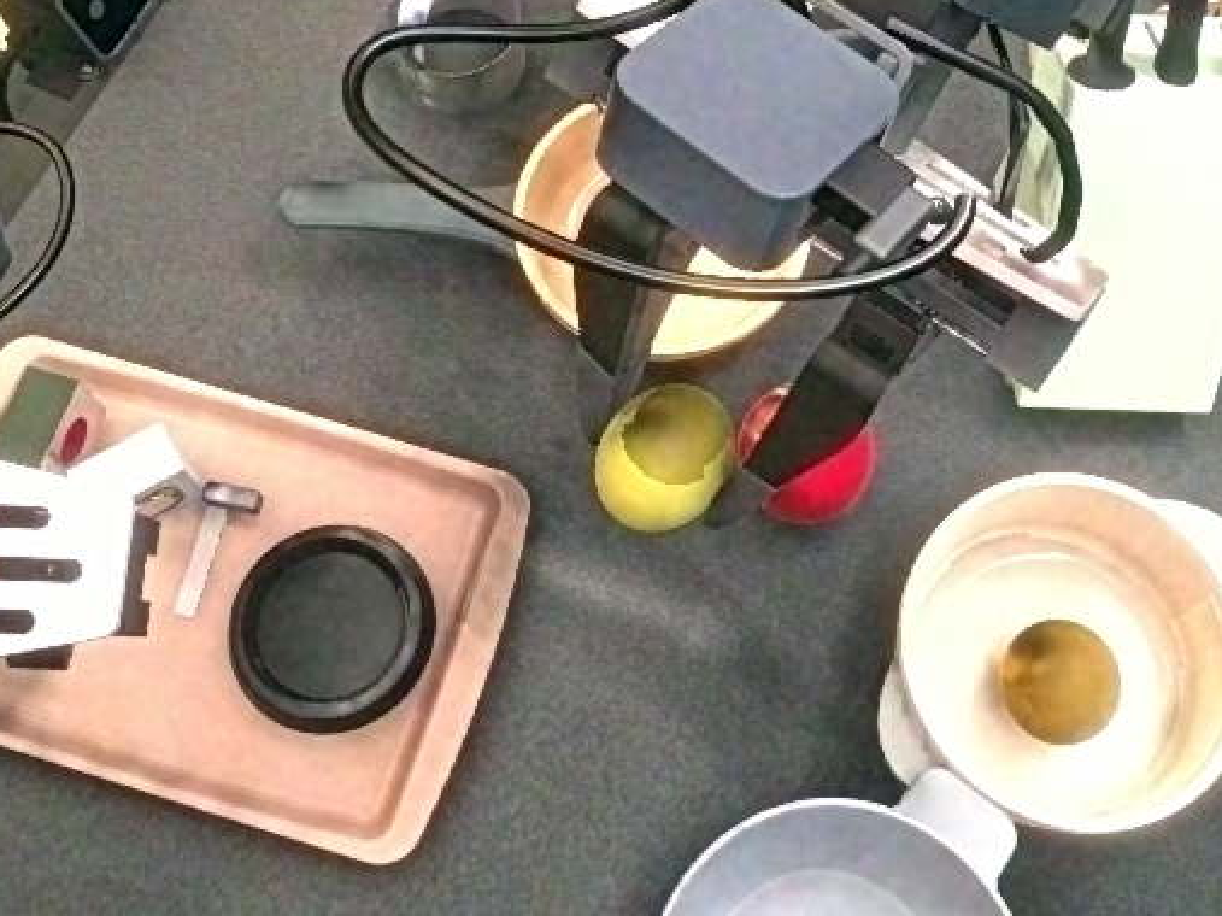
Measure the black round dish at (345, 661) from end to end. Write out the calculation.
Real size ≈ 7.3 cm
Edges: (331, 525), (331, 735)
Size in the image = 735 - 525 = 210 px
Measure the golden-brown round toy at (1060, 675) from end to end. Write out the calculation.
Real size ≈ 4.1 cm
Edges: (1060, 620), (1060, 744)
Size in the image = 744 - 620 = 124 px
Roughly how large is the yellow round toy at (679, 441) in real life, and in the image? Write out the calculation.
Real size ≈ 4.3 cm
Edges: (609, 512), (719, 402)
Size in the image = sqrt((719 - 609)^2 + (512 - 402)^2) = 156 px
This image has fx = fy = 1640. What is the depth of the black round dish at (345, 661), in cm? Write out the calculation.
Distance from the camera = focal length * real size / size in the image = 1640 * 7.3 / 210 = 57.0 cm
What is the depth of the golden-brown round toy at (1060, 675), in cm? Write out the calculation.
Distance from the camera = focal length * real size / size in the image = 1640 * 4.1 / 124 = 54.2 cm
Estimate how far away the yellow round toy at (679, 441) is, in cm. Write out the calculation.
Distance from the camera = focal length * real size / size in the image = 1640 * 4.3 / 156 = 45.2 cm
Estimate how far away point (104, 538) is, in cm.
47.6
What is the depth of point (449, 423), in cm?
63.2
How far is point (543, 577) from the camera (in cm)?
60.7
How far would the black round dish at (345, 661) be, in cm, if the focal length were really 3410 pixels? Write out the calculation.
Distance from the camera = focal length * real size / size in the image = 3410 * 7.3 / 210 = 118.5 cm
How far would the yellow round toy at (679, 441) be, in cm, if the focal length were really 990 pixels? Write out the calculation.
Distance from the camera = focal length * real size / size in the image = 990 * 4.3 / 156 = 27.3 cm
